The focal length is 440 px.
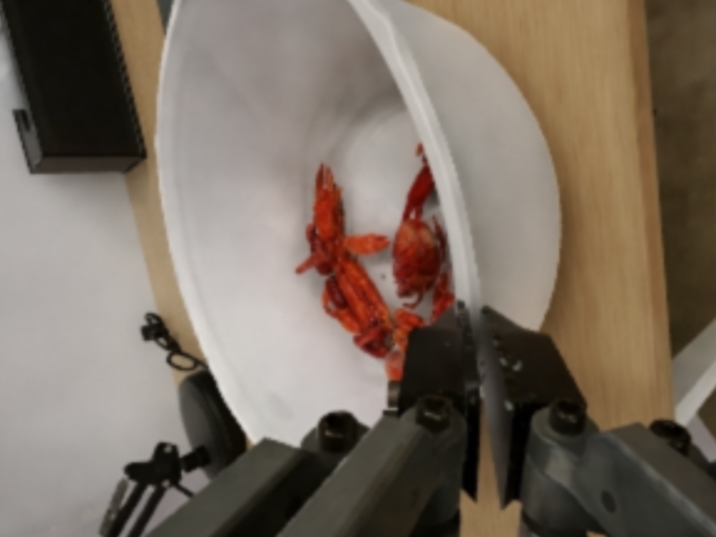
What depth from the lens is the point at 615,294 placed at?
0.168 meters

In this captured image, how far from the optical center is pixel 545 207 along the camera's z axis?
0.516ft

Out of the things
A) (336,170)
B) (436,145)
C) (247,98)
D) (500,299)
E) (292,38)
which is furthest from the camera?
(336,170)

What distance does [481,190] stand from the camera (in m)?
0.125

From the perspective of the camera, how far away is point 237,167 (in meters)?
0.295

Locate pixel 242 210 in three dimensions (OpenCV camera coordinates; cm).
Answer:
(-6.9, -3.8, 30.5)

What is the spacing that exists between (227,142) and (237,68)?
48 millimetres

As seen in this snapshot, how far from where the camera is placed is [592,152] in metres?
0.165

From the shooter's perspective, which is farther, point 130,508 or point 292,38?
point 130,508

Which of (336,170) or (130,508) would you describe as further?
(130,508)

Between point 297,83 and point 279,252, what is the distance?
10.9cm

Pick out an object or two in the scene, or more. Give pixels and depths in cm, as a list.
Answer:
- black desk lamp (162, 471): 53.5 cm
- black tissue box (90, 100): 56.3 cm
- red shell scraps (428, 259): 21.8 cm

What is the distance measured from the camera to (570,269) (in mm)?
182

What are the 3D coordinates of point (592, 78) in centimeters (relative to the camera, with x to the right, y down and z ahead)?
(9.4, -7.6, 16.0)

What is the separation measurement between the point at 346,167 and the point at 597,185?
0.539ft

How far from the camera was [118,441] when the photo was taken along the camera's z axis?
0.685 meters

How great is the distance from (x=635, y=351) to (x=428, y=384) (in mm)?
140

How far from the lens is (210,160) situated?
285 mm
